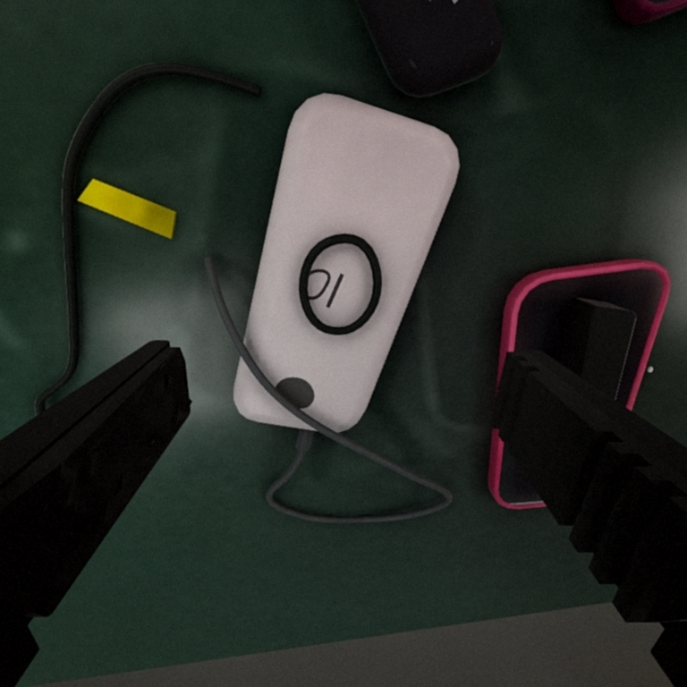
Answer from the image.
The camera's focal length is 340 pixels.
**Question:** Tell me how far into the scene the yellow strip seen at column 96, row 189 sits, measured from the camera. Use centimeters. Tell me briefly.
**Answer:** Roughly 15.9 centimeters from the viewpoint.

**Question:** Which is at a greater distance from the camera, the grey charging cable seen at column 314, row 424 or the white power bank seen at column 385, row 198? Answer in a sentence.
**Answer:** The grey charging cable lies farther out.

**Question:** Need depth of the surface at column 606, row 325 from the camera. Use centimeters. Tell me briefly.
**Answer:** Estimated at 16.2 centimeters.

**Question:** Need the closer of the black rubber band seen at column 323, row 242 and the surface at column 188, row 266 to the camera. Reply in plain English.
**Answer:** Should be the black rubber band seen at column 323, row 242.

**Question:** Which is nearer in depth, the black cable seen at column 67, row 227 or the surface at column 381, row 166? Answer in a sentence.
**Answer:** It's the surface at column 381, row 166.

